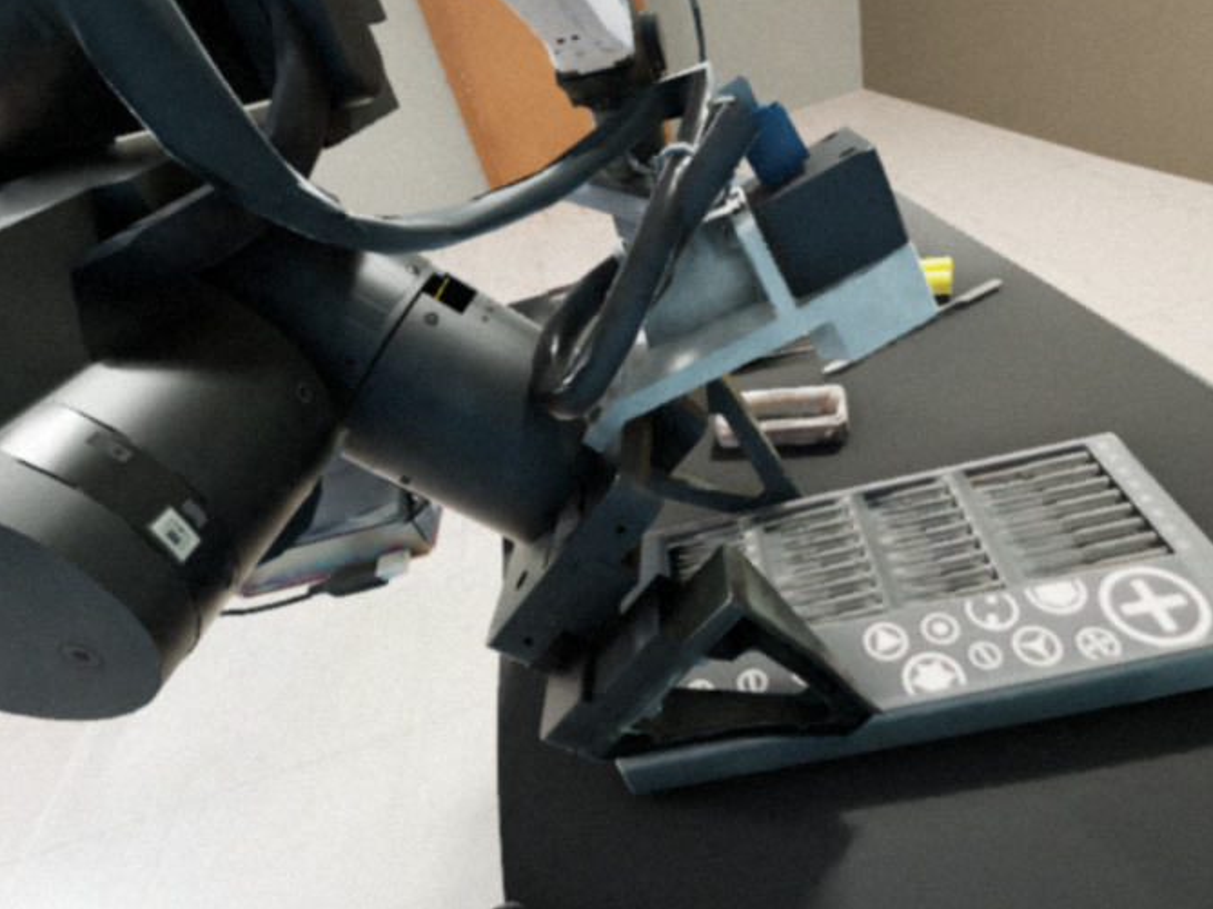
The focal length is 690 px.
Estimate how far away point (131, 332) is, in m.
0.114
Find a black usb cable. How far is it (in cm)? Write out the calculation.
Location: (356, 574)
Endpoints: (237, 614), (409, 562)
Span in pixels = sqrt((409 - 237)^2 + (614 - 562)^2) = 180 px
Actual span ≈ 8.7 cm
Depth = focal length * actual span / span in pixels = 690 * 8.7 / 180 = 33.3 cm
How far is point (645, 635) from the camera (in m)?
0.152
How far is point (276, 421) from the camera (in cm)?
12.8
